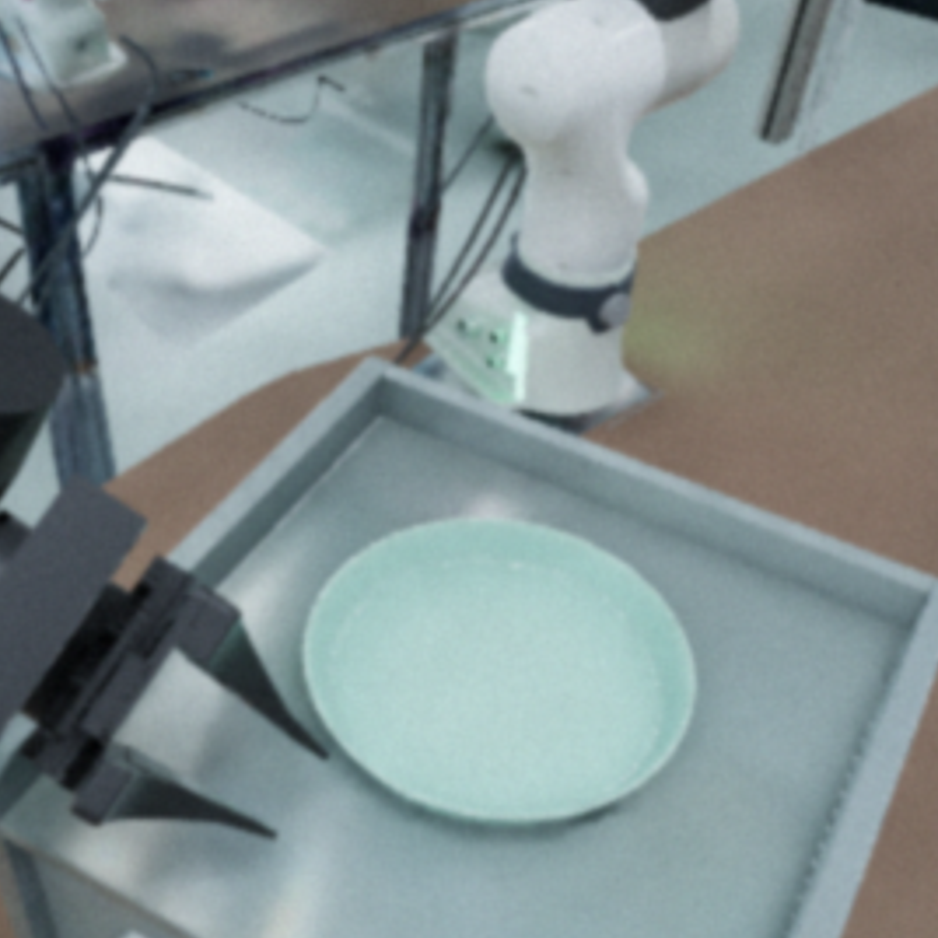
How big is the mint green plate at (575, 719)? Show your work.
Real size ~ 18.4 cm
Opposite edges: (305, 672), (692, 672)
Size in pixels = 692 - 305 = 387 px
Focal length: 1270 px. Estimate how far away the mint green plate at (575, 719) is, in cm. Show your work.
Depth = focal length * real size / size in pixels = 1270 * 18.4 / 387 = 60.4 cm
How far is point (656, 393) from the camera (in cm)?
131.9
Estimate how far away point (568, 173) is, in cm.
108.5
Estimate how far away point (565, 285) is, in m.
1.187
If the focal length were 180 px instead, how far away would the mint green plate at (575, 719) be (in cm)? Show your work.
Depth = focal length * real size / size in pixels = 180 * 18.4 / 387 = 8.6 cm
